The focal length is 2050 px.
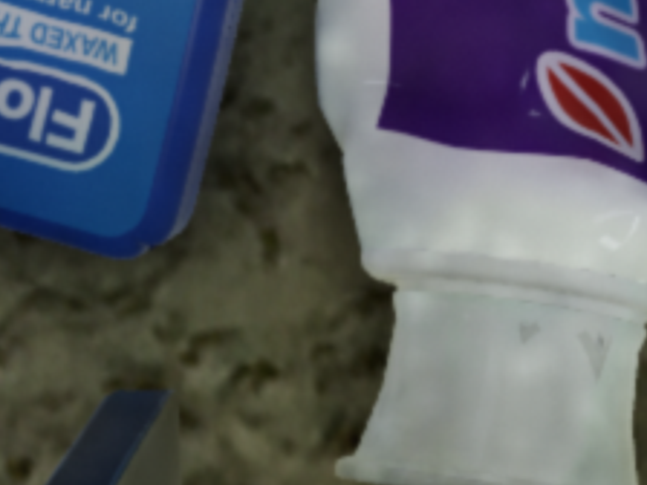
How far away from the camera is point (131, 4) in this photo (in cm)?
20.9

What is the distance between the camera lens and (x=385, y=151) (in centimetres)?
20.9

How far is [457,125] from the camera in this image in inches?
8.14

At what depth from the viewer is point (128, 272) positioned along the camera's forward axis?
0.23 m

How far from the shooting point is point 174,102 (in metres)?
0.21

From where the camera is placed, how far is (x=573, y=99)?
20.3 cm

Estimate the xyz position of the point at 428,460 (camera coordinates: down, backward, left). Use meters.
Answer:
(0.020, -0.194, -0.010)

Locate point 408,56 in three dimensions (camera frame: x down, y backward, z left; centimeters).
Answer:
(-1.9, -21.2, -0.9)

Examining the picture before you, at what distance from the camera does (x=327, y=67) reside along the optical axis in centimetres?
21.7

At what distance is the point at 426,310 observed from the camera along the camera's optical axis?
0.20 m

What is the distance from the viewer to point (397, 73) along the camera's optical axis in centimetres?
21.4
